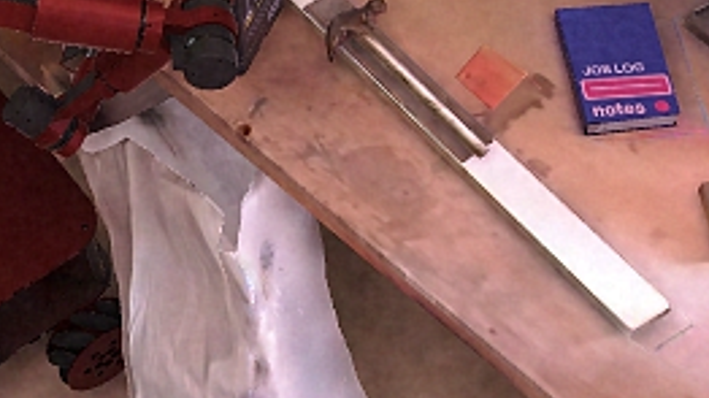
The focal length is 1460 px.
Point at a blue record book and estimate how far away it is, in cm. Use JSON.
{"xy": [604, 69], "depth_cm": 213.4}
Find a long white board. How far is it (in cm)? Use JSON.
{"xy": [639, 312], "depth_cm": 190.2}
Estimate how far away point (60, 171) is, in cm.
267.6
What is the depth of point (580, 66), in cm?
213.9
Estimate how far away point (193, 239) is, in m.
2.29
